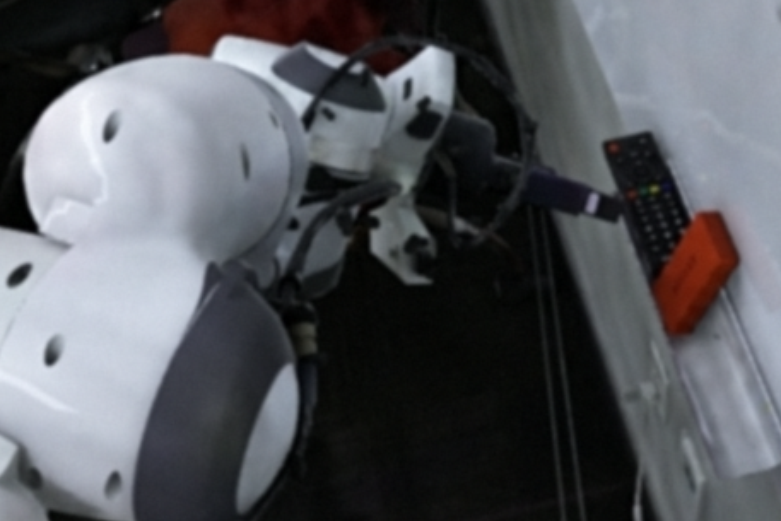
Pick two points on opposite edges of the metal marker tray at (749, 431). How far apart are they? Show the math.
Real size ≈ 6.4 cm
Opposite edges: (669, 348), (738, 322)
Size in the image = √((738 − 669)² + (348 − 322)²) = 74 px
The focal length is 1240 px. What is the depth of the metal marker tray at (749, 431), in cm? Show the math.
Depth = focal length × real size ÷ size in the image = 1240 × 6.4 ÷ 74 = 107.2 cm
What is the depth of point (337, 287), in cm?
228.8
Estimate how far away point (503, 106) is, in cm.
252.5
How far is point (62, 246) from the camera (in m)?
0.533
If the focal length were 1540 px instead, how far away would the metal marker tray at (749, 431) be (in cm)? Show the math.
Depth = focal length × real size ÷ size in the image = 1540 × 6.4 ÷ 74 = 133.2 cm
